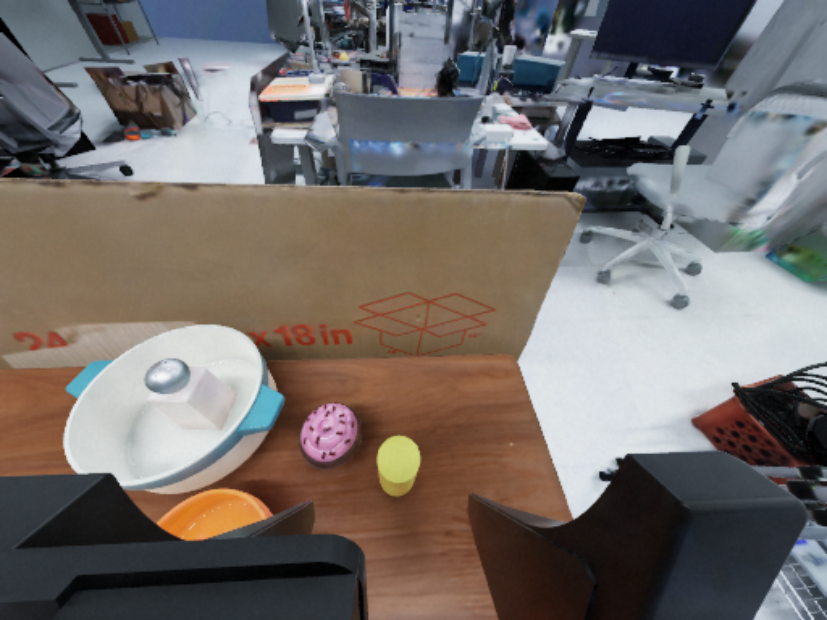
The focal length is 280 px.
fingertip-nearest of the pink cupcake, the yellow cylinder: yellow cylinder
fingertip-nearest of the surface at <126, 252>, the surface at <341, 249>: surface at <341, 249>
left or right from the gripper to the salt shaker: left
